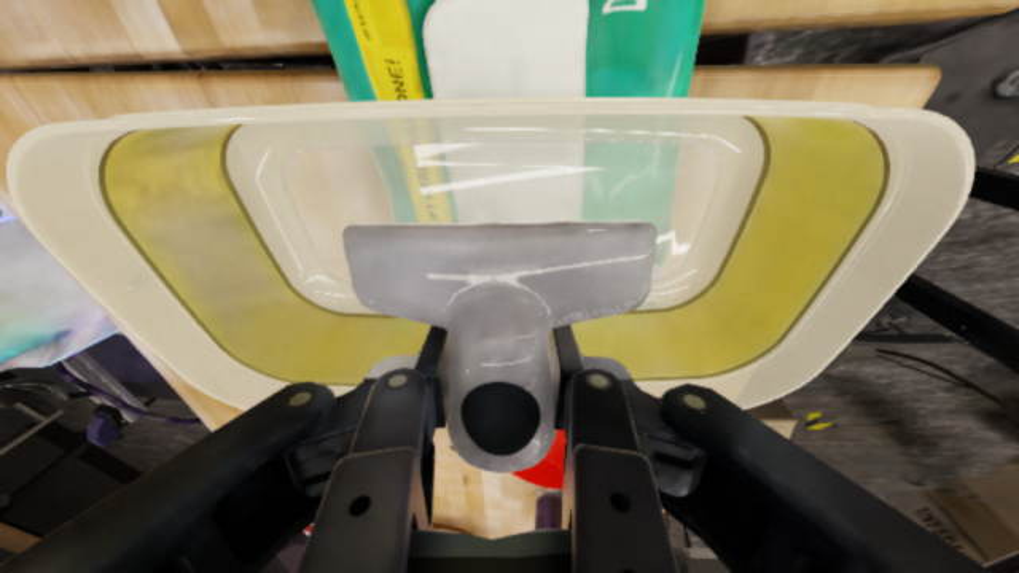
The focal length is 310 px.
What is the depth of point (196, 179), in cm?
11.3
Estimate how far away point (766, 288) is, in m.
0.13
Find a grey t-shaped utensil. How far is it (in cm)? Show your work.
Pixel: (510, 314)
Edges: (499, 223), (502, 472)
Size in pixels = √((502 − 499)² + (472 − 223)²) = 249 px
True size ≈ 6.9 cm
Distance from the camera = focal length × true size / size in pixels = 310 × 6.9 / 249 = 8.6 cm
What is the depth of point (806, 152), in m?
0.11
